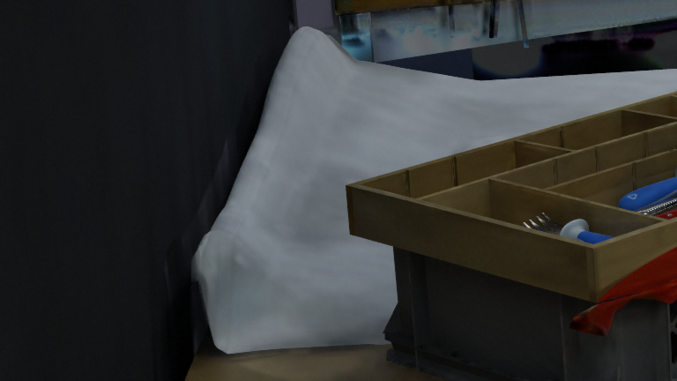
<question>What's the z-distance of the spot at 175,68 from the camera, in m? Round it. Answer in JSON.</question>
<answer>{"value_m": 2.3}</answer>
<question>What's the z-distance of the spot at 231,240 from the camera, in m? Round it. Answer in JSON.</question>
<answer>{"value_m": 2.3}</answer>
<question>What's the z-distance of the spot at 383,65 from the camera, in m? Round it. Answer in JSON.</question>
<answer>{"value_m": 3.2}</answer>
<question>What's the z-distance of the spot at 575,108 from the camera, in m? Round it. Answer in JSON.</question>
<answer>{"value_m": 3.0}</answer>
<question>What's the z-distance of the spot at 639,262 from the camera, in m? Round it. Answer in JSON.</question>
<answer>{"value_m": 1.9}</answer>
